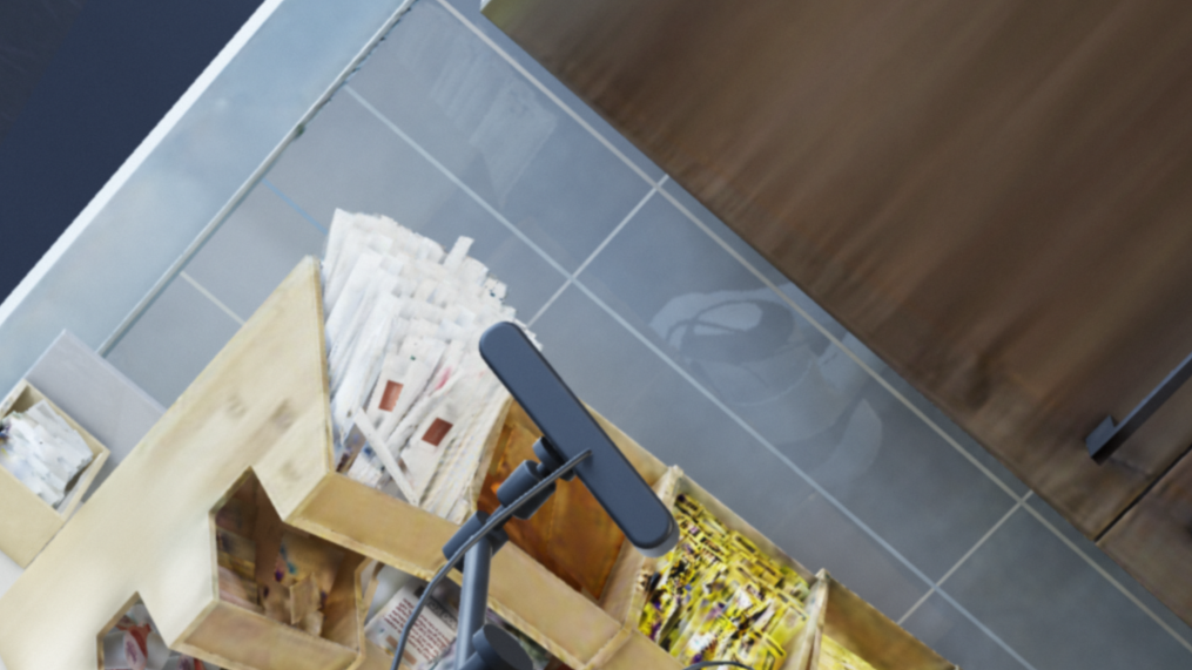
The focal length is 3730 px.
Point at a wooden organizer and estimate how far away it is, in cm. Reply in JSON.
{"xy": [136, 616], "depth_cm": 282.0}
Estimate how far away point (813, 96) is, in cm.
259.7
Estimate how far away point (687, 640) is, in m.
2.897
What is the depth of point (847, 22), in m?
2.575
